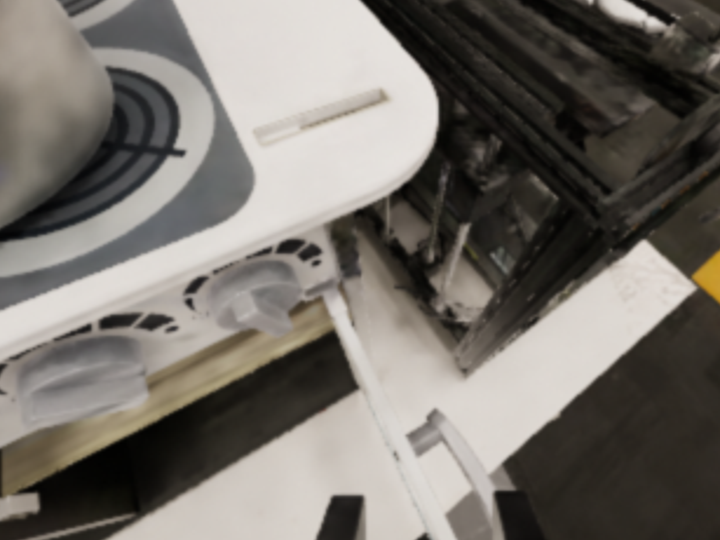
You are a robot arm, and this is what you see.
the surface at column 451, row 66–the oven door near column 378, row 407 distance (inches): 8.4
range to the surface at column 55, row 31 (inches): 4.9
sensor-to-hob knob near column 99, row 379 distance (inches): 6.8
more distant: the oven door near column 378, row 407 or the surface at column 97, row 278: oven door near column 378, row 407
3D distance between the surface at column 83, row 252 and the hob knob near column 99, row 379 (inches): 2.5
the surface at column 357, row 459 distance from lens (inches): 22.7
